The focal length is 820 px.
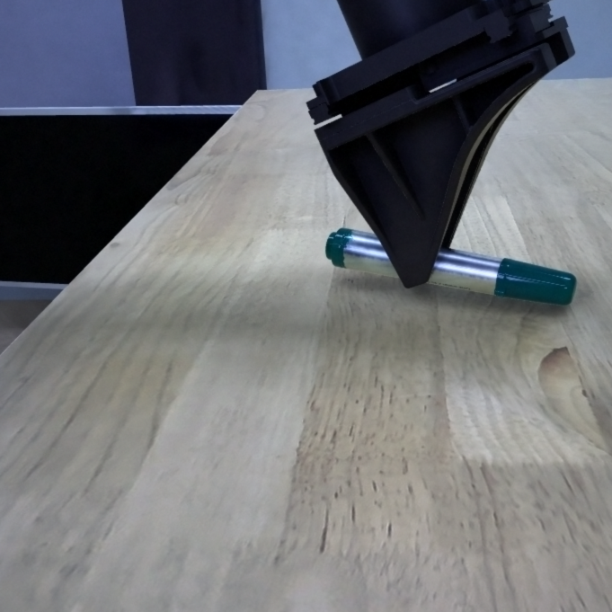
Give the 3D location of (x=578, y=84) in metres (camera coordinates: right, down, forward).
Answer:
(0.304, -0.248, 0.906)

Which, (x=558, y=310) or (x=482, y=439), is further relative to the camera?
(x=558, y=310)

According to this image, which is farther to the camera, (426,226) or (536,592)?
(426,226)

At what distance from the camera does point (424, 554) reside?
22.4cm

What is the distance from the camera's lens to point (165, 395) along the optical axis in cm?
31.4

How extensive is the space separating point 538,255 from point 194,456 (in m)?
0.234

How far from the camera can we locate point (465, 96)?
331mm

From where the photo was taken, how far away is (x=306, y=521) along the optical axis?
0.240 m

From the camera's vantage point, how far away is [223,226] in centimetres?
50.2

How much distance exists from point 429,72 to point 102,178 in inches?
61.12

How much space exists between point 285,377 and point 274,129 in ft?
1.584

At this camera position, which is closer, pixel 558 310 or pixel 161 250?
pixel 558 310

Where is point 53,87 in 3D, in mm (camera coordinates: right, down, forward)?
(-617, -534, 2004)

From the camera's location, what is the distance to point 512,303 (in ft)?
1.226

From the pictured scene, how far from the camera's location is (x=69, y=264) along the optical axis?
6.224 ft

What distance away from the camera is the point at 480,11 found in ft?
0.993

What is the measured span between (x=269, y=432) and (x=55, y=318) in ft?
0.496
